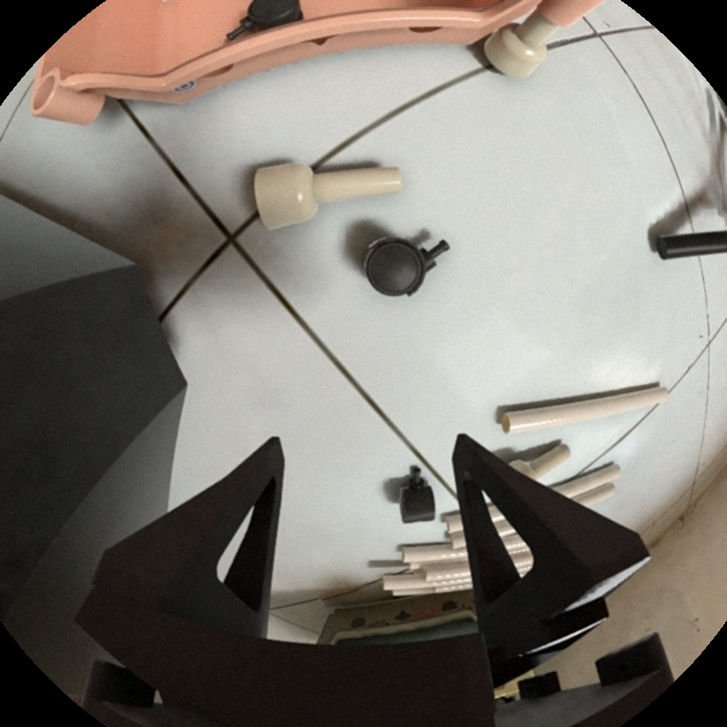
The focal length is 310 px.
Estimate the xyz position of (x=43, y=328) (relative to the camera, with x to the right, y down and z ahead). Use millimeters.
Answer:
(-137, -15, 79)

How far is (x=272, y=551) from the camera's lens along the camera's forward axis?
88 mm

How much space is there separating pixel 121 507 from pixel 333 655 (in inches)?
6.67

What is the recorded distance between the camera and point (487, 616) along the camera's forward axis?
67mm

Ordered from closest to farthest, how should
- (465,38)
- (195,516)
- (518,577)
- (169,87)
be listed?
1. (195,516)
2. (518,577)
3. (169,87)
4. (465,38)

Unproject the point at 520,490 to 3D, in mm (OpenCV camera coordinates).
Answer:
(39, 32, 65)

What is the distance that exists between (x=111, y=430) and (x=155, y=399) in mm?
40

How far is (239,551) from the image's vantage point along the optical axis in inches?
3.24

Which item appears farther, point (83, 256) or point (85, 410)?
point (83, 256)

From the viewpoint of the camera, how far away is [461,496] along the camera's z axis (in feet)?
0.328

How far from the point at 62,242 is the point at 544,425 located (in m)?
0.396

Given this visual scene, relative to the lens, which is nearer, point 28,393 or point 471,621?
point 28,393

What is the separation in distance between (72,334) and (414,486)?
10.95 inches

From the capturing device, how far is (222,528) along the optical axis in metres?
0.057

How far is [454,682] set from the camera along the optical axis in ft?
0.078

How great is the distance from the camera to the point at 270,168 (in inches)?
5.91

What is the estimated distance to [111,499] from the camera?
0.108m
